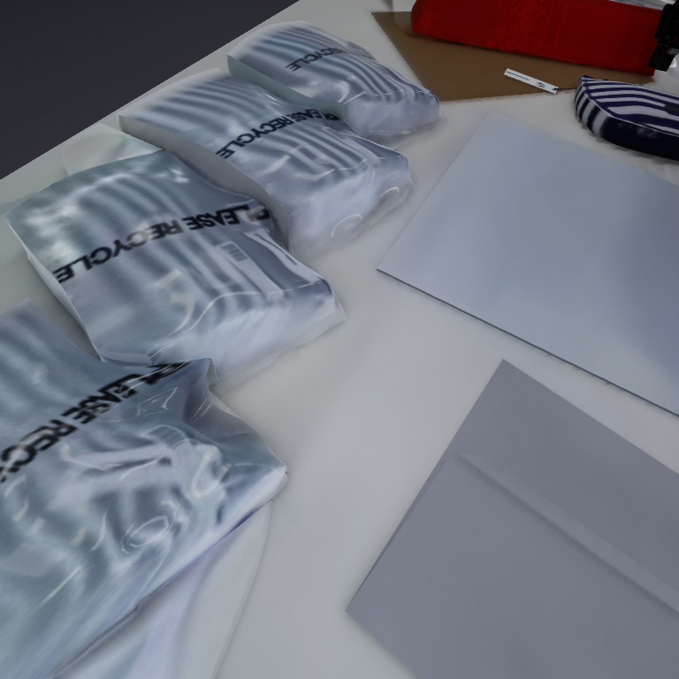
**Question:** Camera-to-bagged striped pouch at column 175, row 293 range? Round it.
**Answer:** 18 inches

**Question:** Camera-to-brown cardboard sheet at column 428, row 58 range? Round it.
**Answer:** 37 inches

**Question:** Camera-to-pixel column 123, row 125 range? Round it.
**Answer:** 25 inches

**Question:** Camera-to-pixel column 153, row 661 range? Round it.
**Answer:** 14 inches

